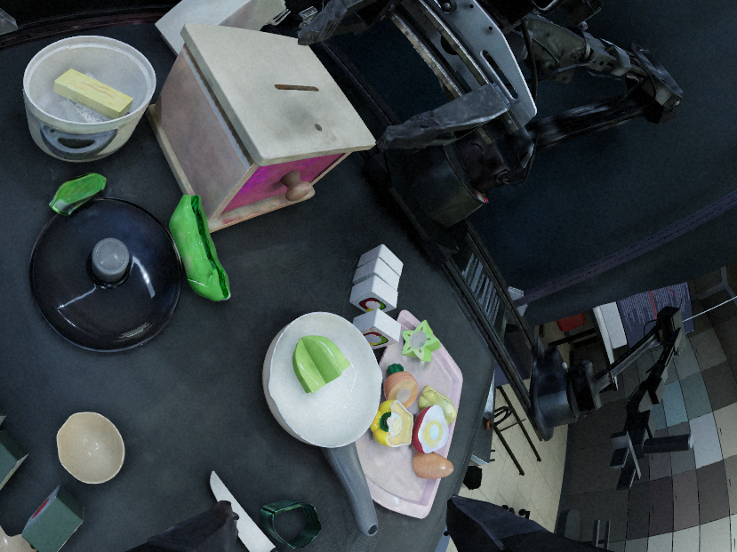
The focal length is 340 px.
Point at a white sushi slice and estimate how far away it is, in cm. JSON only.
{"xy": [368, 268], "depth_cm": 36.6}
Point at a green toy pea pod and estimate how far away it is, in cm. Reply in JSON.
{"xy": [190, 246], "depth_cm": 24.0}
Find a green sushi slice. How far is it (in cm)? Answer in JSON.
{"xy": [57, 515], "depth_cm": 10.4}
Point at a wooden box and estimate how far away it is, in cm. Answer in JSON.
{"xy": [212, 131], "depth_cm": 23.1}
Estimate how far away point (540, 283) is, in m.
0.658
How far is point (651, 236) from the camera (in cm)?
44.8
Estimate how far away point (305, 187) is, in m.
0.284
